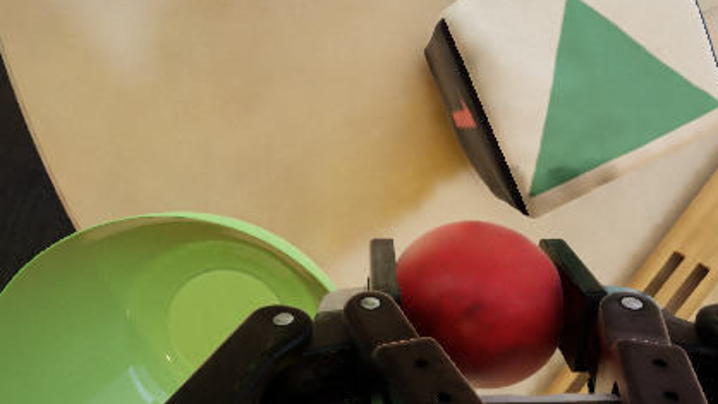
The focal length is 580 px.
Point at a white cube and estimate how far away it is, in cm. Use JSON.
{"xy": [555, 88], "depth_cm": 19.1}
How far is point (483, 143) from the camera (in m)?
0.212
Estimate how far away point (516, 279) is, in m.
0.135
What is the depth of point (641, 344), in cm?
10.4
